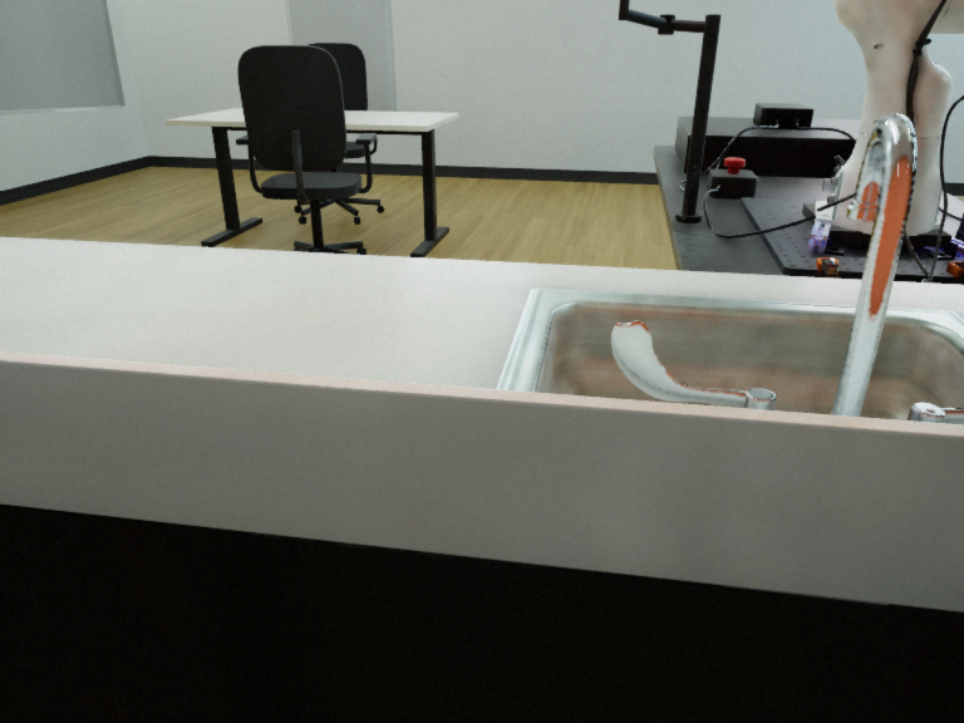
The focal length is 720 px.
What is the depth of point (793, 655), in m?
0.419
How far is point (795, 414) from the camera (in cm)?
37.1
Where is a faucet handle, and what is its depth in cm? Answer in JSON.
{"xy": [642, 365], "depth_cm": 48.8}
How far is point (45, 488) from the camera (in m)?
0.468
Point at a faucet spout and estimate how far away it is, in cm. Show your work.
Location: (888, 211)
Edges: (832, 412), (900, 114)
Span in pixels = √((900 − 832)² + (412 − 114)²) = 306 px
Actual span ≈ 18.2 cm
Distance = focal length × actual span / span in pixels = 720 × 18.2 / 306 = 42.8 cm
